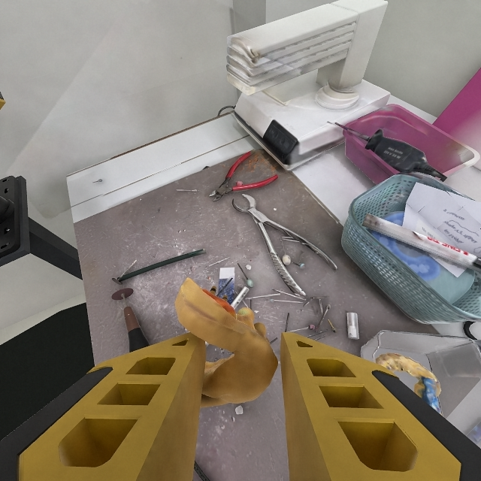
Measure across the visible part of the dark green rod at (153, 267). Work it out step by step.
Actual size ≈ 12.9 cm
Endpoints: (121, 278), (205, 250)
Size in the image = sqrt((205 - 121)^2 + (278 - 250)^2) = 89 px
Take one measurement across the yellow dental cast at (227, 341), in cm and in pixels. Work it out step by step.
Actual size ≈ 4.4 cm
Endpoints: (214, 286), (243, 402)
Size in the image = sqrt((243 - 214)^2 + (402 - 286)^2) = 120 px
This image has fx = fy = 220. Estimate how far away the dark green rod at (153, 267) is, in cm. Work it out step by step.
Distance = focal length * actual size / size in the image = 220 * 12.9 / 89 = 31.9 cm
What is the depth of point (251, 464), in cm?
22.2
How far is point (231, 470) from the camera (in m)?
0.221
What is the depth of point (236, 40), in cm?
30.3
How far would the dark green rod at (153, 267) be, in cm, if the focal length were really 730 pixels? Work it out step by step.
Distance = focal length * actual size / size in the image = 730 * 12.9 / 89 = 105.8 cm
